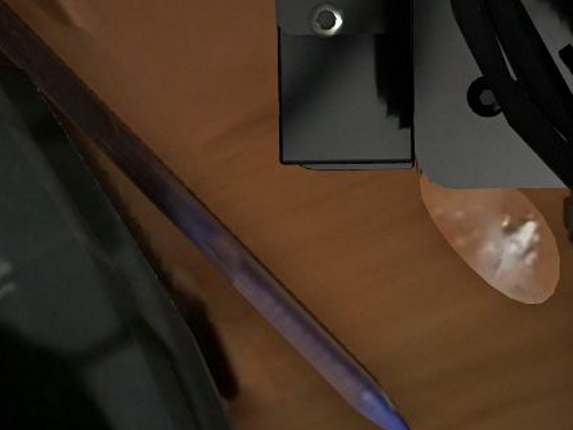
[INFO] depth to point (43, 196) (m): 0.658
[INFO] the pen at (0, 26) distance to camera (m): 0.732
[INFO] viewer distance to point (352, 112) (m): 0.512
[INFO] distance camera to point (533, 242) (m): 0.713
[INFO] range to point (93, 251) (m): 0.664
[INFO] measured distance point (533, 242) to the pen at (0, 26) (m): 0.123
[INFO] point (208, 403) distance from lens (m): 0.668
